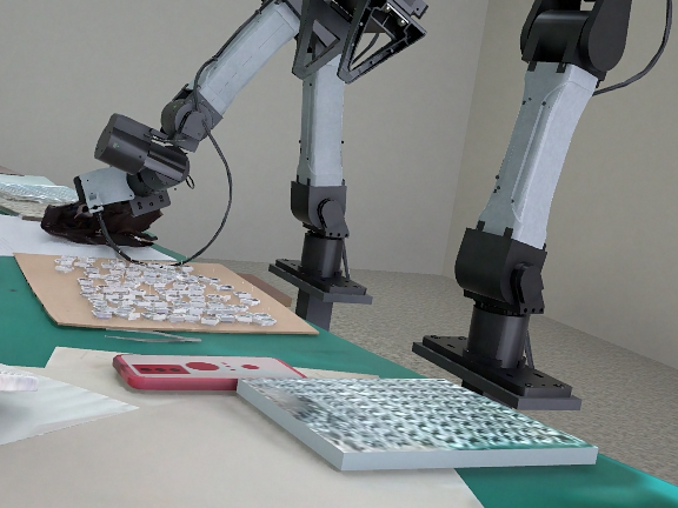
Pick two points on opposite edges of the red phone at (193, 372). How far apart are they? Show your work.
True span ≈ 16.7 cm
Endpoints: (117, 371), (303, 375)
Span in the image = sqrt((303 - 117)^2 + (375 - 371)^2) = 186 px
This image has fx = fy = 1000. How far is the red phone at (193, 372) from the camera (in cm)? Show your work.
Distance from the camera = focal length * true span / span in the image = 1000 * 16.7 / 186 = 89.8 cm
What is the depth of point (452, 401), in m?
0.837
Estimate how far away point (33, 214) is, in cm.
173.8
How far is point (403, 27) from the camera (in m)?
0.877
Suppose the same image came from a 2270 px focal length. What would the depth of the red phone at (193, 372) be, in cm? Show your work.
Distance from the camera = focal length * true span / span in the image = 2270 * 16.7 / 186 = 203.8 cm
